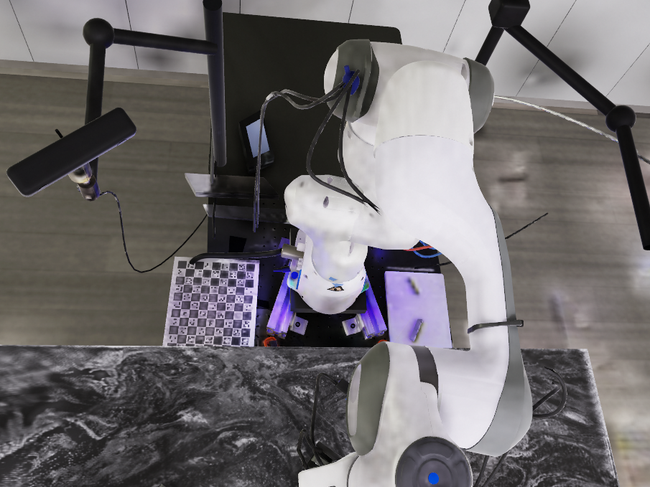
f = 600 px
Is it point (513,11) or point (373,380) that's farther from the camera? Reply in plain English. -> Point (513,11) is further away.
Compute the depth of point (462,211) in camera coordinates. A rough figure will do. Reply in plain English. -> Close to 25 in.
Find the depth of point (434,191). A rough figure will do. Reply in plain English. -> About 24 in.
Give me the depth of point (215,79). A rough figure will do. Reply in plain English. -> Roughly 45 in.
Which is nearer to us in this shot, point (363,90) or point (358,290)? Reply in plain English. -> Pretty sure it's point (363,90).
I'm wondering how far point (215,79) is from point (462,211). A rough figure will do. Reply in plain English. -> Estimated: 27 in.
